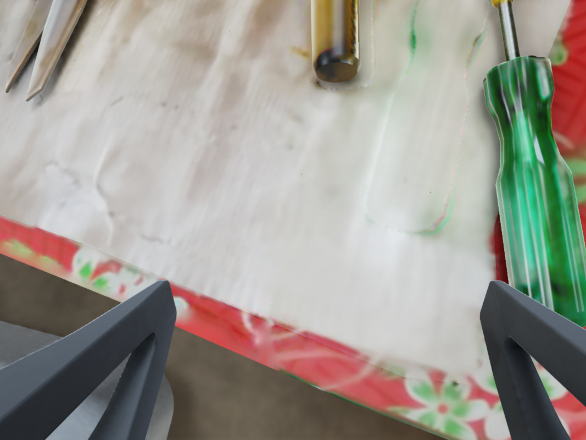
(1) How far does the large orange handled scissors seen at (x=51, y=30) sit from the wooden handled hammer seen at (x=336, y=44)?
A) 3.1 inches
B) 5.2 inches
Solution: B)
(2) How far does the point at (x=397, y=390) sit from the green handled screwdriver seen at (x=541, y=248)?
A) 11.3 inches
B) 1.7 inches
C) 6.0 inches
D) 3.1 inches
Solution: D)
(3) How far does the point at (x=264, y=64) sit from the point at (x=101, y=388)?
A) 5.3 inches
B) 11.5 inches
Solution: B)
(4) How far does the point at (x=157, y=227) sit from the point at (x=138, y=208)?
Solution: 0.5 inches
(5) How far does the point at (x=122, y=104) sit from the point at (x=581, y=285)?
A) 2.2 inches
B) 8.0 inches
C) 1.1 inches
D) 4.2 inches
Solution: B)
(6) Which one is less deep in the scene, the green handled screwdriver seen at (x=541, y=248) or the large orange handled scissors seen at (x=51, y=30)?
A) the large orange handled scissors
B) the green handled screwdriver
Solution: B)
